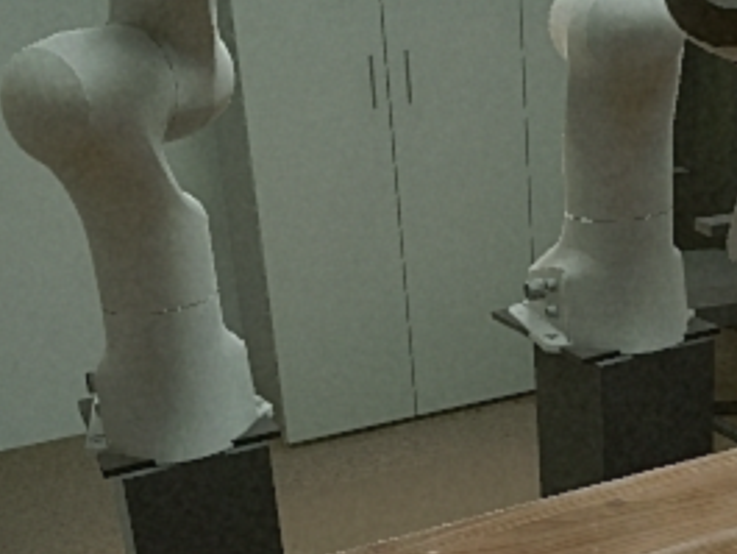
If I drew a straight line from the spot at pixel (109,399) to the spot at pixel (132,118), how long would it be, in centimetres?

about 26.9 centimeters

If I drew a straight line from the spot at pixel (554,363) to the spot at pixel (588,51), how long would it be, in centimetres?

about 35.8 centimeters

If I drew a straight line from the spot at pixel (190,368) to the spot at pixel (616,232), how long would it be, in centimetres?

about 46.0 centimeters

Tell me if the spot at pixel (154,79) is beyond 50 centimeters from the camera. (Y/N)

Y

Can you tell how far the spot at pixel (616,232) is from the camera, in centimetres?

about 111.1 centimeters

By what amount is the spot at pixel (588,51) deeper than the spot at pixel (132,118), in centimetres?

about 14.3 centimeters

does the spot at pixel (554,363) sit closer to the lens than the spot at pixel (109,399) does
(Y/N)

N

